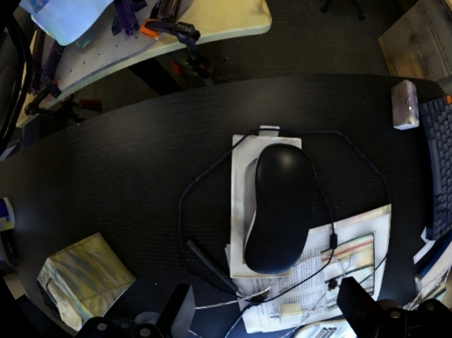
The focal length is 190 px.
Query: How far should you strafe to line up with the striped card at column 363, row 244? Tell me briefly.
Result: Just about 183 millimetres to the right.
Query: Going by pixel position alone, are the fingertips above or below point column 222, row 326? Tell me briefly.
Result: In the photo, the fingertips are above point column 222, row 326.
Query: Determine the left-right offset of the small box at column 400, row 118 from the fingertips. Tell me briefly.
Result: Estimate: 250 millimetres to the right.
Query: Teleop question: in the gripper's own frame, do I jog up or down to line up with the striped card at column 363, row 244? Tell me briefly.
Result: It's down in the gripper's frame.
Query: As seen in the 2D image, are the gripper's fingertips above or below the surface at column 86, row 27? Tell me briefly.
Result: The gripper's fingertips appear below the surface at column 86, row 27 in the 2D image.
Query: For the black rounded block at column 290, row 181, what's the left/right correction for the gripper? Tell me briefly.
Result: Close to 36 millimetres to the right.
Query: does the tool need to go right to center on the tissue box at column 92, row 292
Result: no
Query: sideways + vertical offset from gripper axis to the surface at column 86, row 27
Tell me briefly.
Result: Shift 284 millimetres to the left and 301 millimetres up.
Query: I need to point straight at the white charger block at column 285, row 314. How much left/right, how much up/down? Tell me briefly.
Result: Slide 49 millimetres to the right and 172 millimetres down.
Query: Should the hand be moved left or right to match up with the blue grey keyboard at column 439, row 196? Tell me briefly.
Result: I'd say right.
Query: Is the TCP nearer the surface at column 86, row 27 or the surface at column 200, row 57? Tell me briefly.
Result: Closest is the surface at column 200, row 57.
